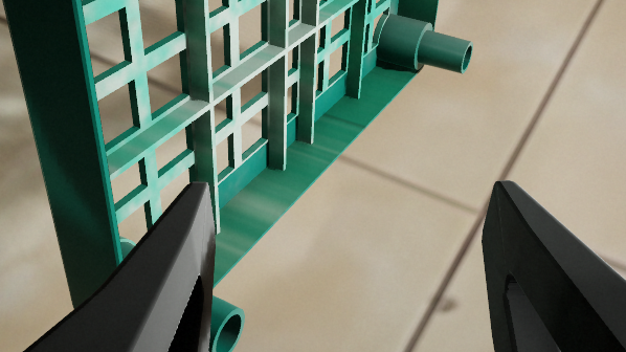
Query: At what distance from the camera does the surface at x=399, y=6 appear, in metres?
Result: Somewhere near 0.348 metres.
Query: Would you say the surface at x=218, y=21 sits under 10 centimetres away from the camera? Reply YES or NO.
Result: NO
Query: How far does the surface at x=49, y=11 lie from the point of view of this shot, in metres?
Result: Somewhere near 0.137 metres.
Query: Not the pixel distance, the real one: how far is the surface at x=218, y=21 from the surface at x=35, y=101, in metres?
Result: I'd say 0.072 metres.
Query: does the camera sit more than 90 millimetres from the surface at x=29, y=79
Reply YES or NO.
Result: YES
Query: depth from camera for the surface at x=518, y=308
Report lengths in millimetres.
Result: Depth: 105 millimetres.
